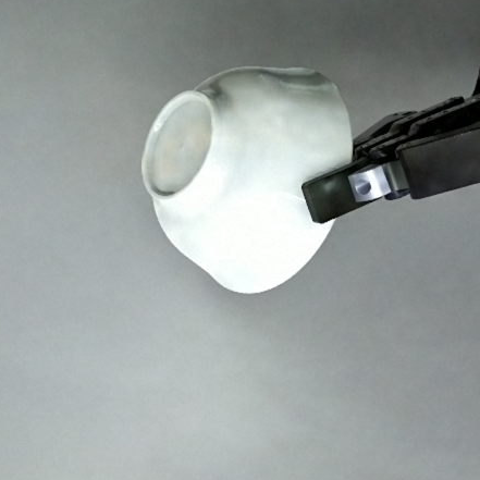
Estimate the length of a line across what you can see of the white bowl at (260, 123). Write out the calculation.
True size ≈ 11.8 cm
Opposite edges: (247, 66), (247, 292)
Size in pixels = 292 - 66 = 226 px
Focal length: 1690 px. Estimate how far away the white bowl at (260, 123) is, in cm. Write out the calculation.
Distance = focal length × true size / size in pixels = 1690 × 11.8 / 226 = 88.2 cm
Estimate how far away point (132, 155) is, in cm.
99.8
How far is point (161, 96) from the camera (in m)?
1.027
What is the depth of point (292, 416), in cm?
88.7
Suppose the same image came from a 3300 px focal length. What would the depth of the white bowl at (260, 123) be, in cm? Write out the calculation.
Distance = focal length × true size / size in pixels = 3300 × 11.8 / 226 = 172.3 cm
